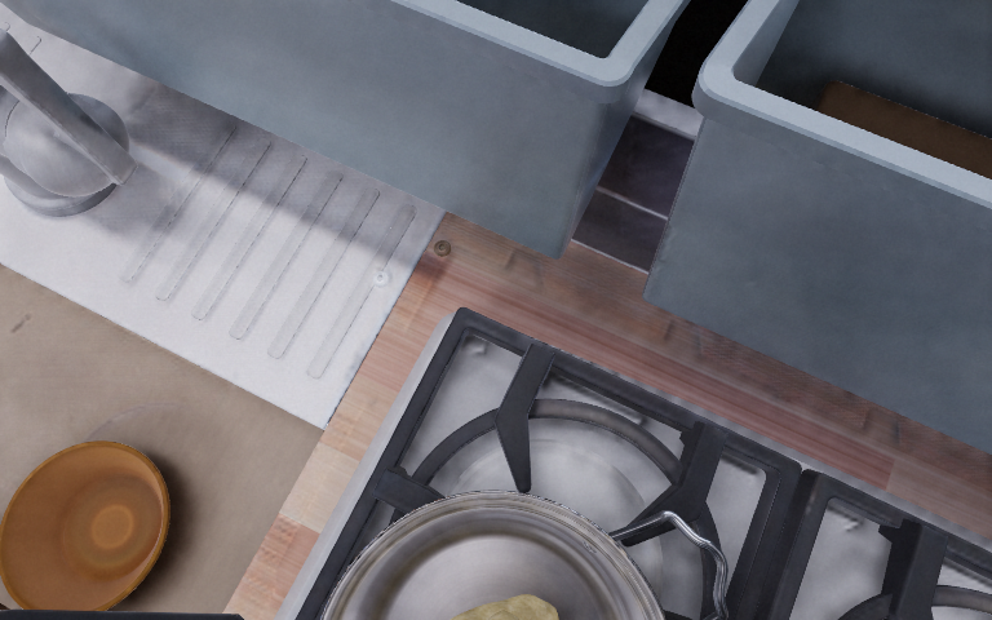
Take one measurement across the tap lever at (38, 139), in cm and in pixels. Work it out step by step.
True span ≈ 3.4 cm
Endpoints: (18, 167), (72, 93)
Span in pixels = sqrt((72 - 18)^2 + (167 - 93)^2) = 92 px
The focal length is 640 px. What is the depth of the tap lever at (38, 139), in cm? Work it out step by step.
Depth = focal length * true span / span in pixels = 640 * 3.4 / 92 = 23.7 cm
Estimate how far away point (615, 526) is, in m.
0.22
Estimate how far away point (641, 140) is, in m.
0.19
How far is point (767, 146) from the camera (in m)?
0.11
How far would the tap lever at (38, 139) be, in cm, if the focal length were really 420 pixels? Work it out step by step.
Depth = focal length * true span / span in pixels = 420 * 3.4 / 92 = 15.5 cm
